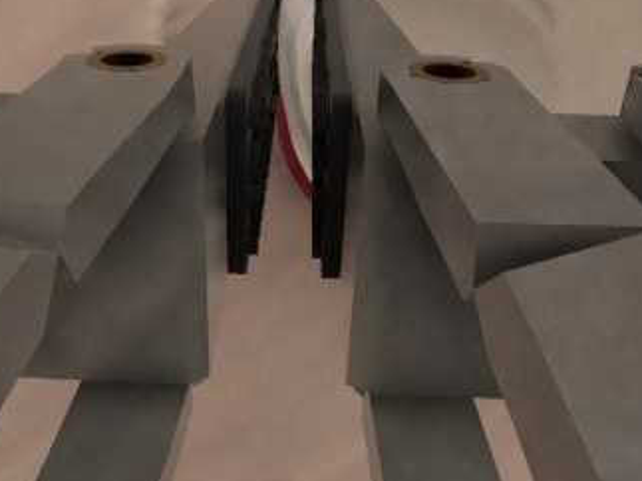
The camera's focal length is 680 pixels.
Q: What's the distance from my viewpoint to point column 233, row 10?
A: The camera is 0.089m from point column 233, row 10.
Q: What's the distance from my viewpoint to point column 414, row 235?
A: The camera is 0.051m from point column 414, row 235.
Q: What's the distance from my viewpoint to point column 34, row 334?
A: The camera is 0.027m from point column 34, row 334.
Q: What's the distance from my viewpoint to point column 227, row 8?
A: The camera is 0.090m from point column 227, row 8.
Q: What's the distance from my viewpoint to point column 257, row 134?
A: The camera is 0.070m from point column 257, row 134.
Q: What's the distance from my viewpoint to point column 541, row 124?
A: The camera is 0.041m from point column 541, row 124.
Q: Camera-to-point column 487, row 4 range?
A: The camera is 0.200m from point column 487, row 4.
